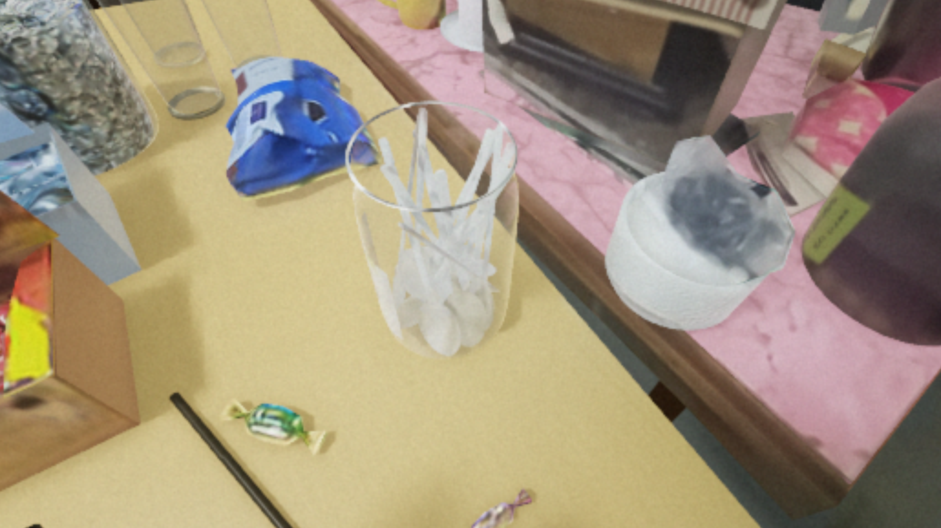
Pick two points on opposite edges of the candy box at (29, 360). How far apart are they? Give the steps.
Actual size ≈ 15.4 cm
Edges: (29, 211), (29, 478)
Size in the image = 478 - 211 = 267 px
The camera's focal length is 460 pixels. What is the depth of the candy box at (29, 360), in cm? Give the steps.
Depth = focal length * actual size / size in the image = 460 * 15.4 / 267 = 26.5 cm
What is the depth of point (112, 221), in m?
0.362
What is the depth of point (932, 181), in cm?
27.7
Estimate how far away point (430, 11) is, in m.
0.628
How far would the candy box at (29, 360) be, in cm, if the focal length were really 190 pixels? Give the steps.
Depth = focal length * actual size / size in the image = 190 * 15.4 / 267 = 11.0 cm
